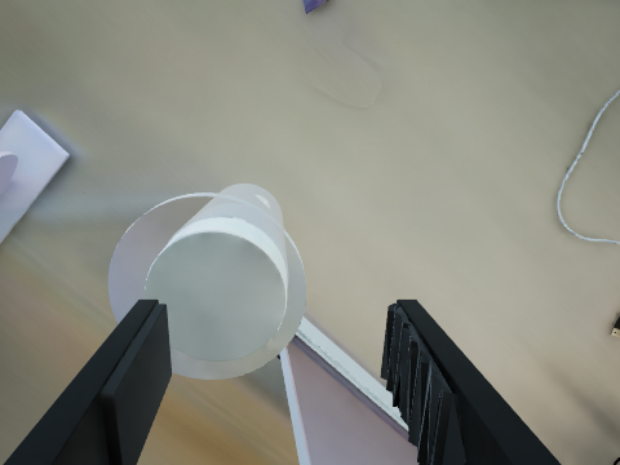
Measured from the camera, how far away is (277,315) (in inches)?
7.62

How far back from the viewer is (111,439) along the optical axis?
0.086 m

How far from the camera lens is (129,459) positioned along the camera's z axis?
3.67 inches

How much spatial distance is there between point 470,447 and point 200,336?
5.42 inches

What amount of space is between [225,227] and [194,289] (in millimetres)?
33

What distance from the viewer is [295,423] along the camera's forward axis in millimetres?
318

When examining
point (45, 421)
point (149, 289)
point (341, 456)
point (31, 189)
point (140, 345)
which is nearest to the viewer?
point (45, 421)

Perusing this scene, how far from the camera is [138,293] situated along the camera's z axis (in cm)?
36.6

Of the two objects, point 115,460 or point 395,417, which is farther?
point 395,417

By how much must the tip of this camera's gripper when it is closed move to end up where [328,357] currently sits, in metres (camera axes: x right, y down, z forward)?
(0.030, 0.100, 0.307)

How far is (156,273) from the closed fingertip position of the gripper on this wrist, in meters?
0.080

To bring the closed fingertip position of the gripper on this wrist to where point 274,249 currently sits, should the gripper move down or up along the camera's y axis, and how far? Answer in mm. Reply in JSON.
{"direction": "up", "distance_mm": 27}

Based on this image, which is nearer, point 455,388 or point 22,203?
point 455,388

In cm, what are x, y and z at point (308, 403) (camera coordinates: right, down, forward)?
(-0.3, 14.6, 34.5)

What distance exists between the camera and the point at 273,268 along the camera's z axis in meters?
0.187

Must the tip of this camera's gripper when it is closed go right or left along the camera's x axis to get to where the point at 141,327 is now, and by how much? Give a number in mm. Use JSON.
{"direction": "left", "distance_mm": 37}

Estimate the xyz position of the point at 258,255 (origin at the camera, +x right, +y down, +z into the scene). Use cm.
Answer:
(-2.4, 1.1, 18.5)

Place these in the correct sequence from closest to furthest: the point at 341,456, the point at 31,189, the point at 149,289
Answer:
1. the point at 149,289
2. the point at 341,456
3. the point at 31,189

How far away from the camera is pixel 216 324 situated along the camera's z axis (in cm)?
19.2

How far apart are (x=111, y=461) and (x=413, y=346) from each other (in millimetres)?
79

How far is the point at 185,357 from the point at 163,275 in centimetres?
23.5

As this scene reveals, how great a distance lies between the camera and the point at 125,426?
9.1 centimetres

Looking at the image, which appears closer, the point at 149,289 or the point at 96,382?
the point at 96,382

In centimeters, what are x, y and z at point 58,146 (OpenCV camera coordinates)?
(-30.5, -10.4, 46.2)

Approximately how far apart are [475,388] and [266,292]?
114 mm

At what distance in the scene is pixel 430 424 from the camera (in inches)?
3.88

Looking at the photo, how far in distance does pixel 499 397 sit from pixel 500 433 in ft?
0.038
